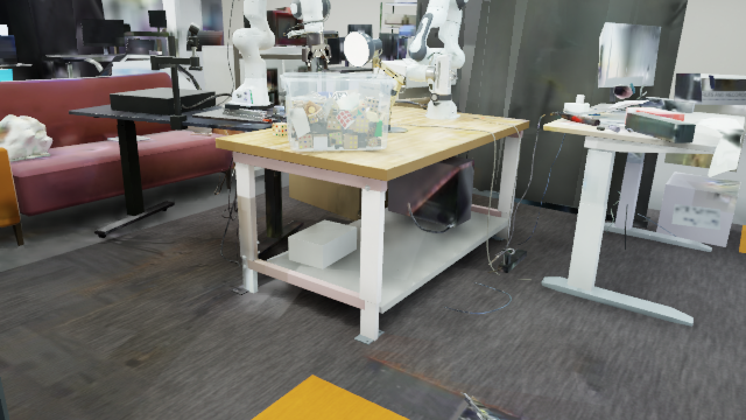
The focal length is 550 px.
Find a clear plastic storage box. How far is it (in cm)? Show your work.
Position in the image: (314, 124)
Edge pixels: (286, 112), (389, 112)
Apparent size = 389 − 286 = 103 px
Actual size ≈ 40.9 cm
Distance from the camera = focal length × actual size ÷ apparent size = 550 × 40.9 ÷ 103 = 218.4 cm
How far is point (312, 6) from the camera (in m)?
2.340
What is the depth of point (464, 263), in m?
3.004
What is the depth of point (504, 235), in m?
3.362
